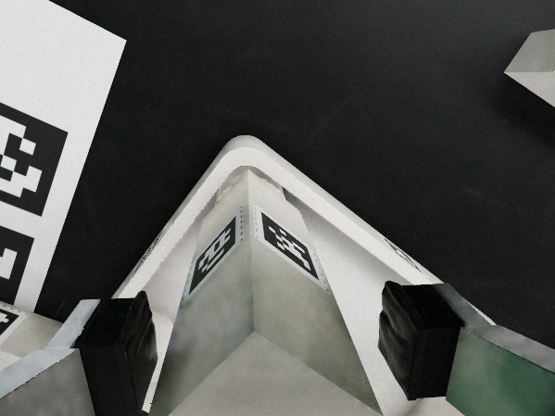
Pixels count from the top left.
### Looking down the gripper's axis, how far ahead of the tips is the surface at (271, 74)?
10.5 cm or so.

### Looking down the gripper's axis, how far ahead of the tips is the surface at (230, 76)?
10.5 cm or so.

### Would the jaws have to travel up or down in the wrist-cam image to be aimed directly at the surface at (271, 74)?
Up, in the camera frame.

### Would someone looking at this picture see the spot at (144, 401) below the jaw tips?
Yes.

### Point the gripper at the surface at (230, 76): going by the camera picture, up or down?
It has to go up to point at the surface at (230, 76).

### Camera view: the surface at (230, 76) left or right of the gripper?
Left.

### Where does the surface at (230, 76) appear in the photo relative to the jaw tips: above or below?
The surface at (230, 76) appears above the jaw tips in the photo.

